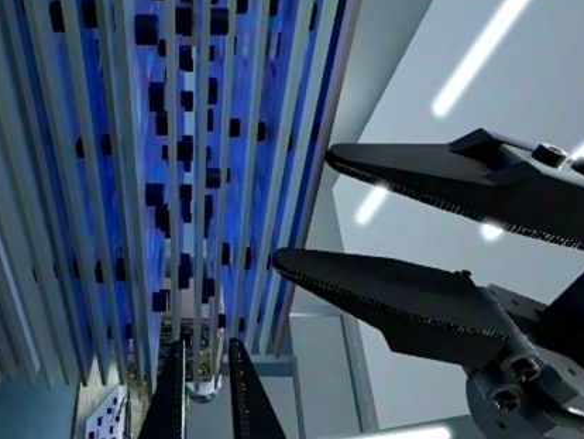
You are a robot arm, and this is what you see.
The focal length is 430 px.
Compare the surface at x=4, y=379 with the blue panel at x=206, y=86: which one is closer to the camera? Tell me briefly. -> Looks like the blue panel at x=206, y=86.
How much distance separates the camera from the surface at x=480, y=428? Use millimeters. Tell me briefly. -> 542 mm from the camera.
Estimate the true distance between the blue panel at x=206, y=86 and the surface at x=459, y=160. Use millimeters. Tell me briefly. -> Straight line: 55 mm.
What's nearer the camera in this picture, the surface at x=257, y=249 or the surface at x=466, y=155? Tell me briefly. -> the surface at x=466, y=155
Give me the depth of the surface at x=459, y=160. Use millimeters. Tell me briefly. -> Approximately 100 mm.
